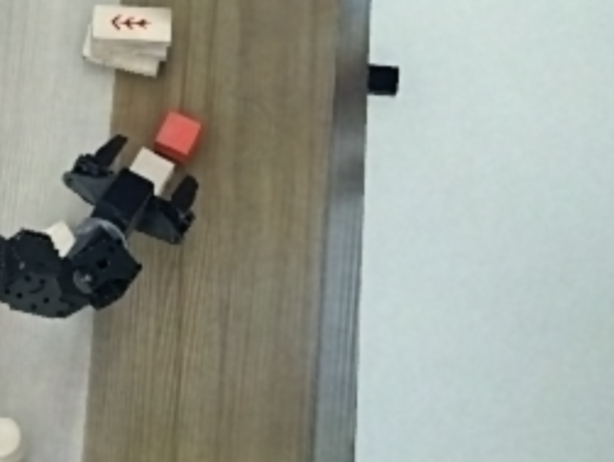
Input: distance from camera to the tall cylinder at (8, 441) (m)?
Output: It's roughly 1.63 m from the lens.
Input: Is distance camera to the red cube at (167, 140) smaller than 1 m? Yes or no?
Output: no
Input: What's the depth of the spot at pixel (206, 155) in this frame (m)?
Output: About 1.78 m from the camera.
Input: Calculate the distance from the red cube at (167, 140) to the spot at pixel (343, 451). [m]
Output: About 0.28 m apart.
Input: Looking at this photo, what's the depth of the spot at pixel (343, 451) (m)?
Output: Around 1.74 m.
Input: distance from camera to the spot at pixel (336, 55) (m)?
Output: Its depth is about 1.80 m.
